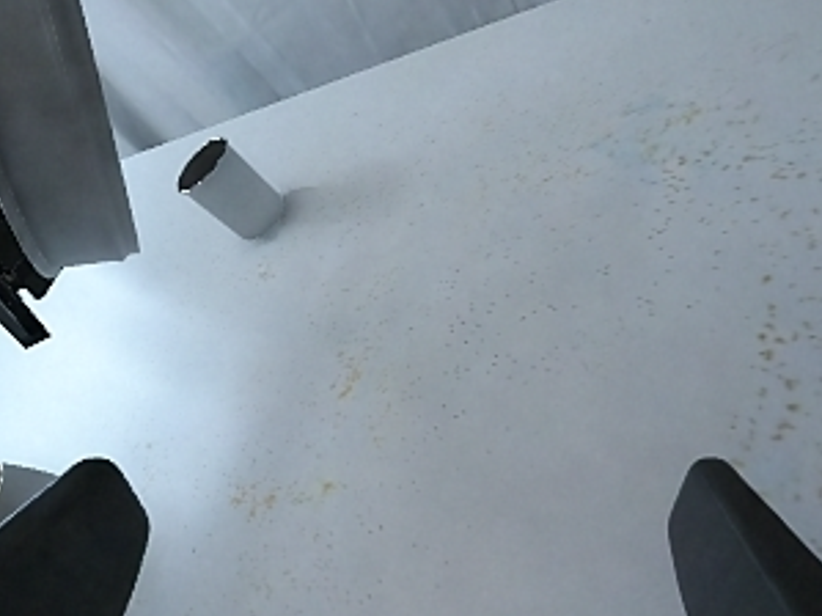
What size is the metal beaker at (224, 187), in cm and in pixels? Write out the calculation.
Actual span ≈ 10.4 cm
Opposite edges: (192, 155), (267, 230)
Span in the image = sqrt((267 - 192)^2 + (230 - 155)^2) = 106 px
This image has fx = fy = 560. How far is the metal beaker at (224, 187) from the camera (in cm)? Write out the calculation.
Distance from the camera = focal length * actual span / span in the image = 560 * 10.4 / 106 = 54.9 cm
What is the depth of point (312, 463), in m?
0.396
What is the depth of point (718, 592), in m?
0.086
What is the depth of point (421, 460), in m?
0.347
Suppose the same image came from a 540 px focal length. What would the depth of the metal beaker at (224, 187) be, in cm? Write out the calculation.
Distance from the camera = focal length * actual span / span in the image = 540 * 10.4 / 106 = 53.0 cm
